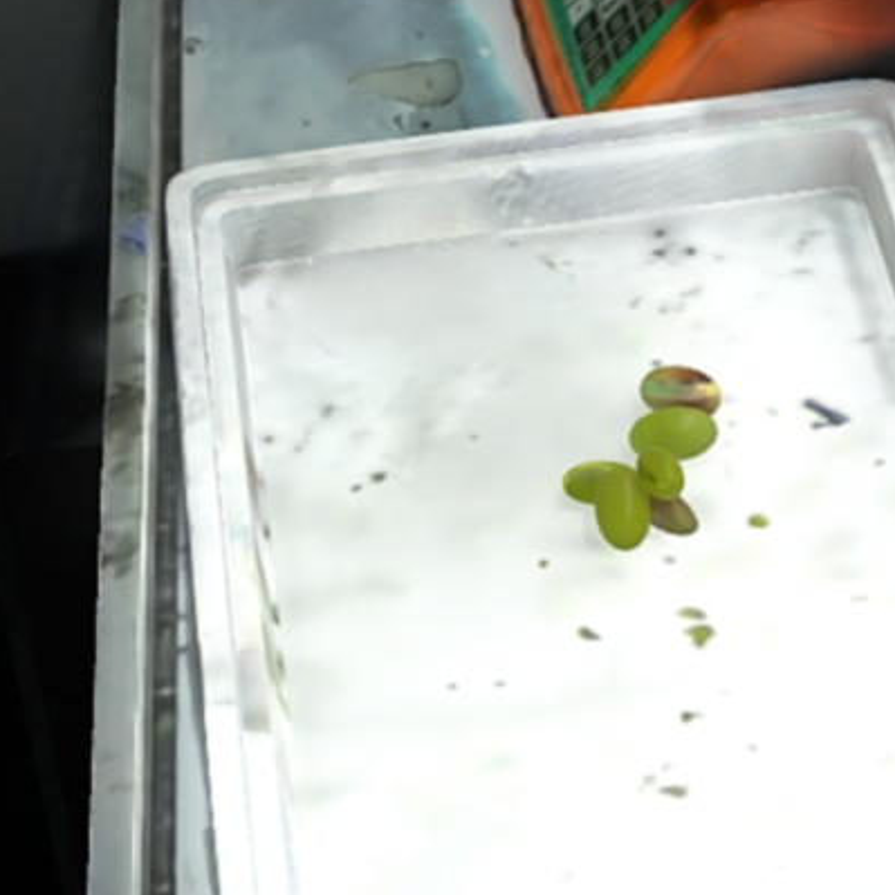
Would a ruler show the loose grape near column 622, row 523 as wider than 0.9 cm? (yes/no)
yes
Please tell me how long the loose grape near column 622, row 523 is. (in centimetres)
3
